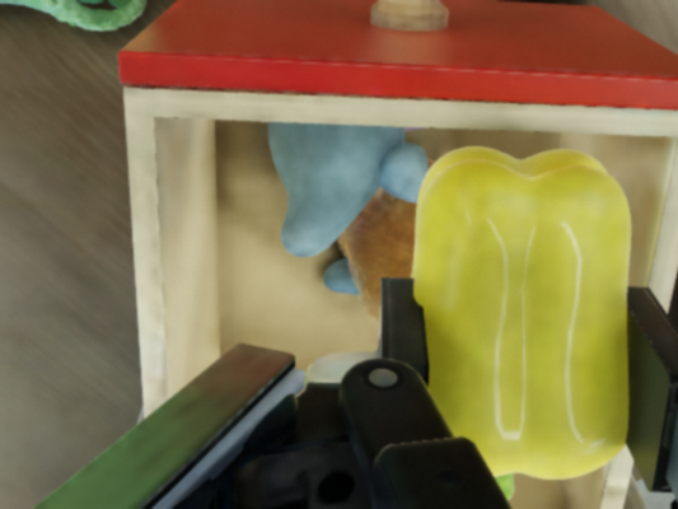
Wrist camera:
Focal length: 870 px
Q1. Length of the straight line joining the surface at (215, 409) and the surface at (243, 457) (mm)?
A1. 7 millimetres

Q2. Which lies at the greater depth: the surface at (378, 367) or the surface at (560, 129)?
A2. the surface at (560, 129)

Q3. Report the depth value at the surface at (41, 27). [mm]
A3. 252 millimetres

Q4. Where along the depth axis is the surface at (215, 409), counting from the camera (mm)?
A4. 108 millimetres

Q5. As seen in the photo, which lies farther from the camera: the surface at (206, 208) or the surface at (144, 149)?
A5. the surface at (206, 208)

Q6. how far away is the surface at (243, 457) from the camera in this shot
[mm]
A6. 110 millimetres

